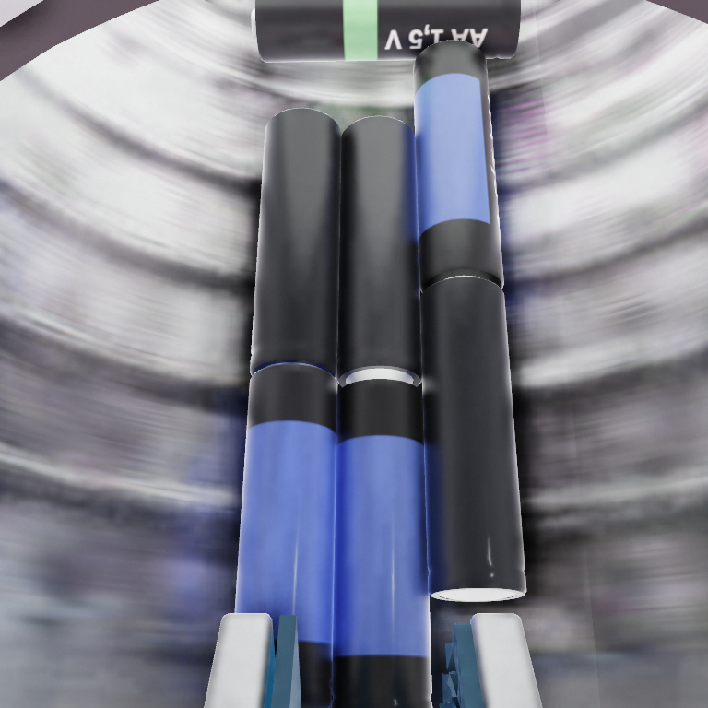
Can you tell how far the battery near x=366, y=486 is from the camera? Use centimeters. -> roughly 12.4 cm
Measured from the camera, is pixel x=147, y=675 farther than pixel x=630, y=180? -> no
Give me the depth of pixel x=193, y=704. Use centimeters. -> roughly 12.1 cm
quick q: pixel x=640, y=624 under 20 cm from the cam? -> yes
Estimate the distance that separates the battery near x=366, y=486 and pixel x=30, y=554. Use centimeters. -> roughly 4.7 cm
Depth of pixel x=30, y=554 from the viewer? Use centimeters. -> roughly 11.4 cm
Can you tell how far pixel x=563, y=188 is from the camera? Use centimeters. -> roughly 15.2 cm
